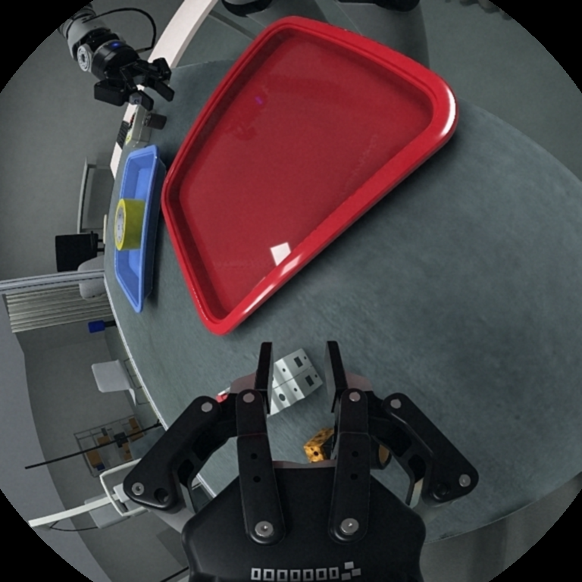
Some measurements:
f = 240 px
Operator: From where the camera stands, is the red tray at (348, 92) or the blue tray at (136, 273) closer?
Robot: the red tray
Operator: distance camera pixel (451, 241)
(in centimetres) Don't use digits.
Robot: thirteen centimetres
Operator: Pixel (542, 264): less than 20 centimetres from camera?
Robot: yes
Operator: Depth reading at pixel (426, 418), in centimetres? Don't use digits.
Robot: eight centimetres
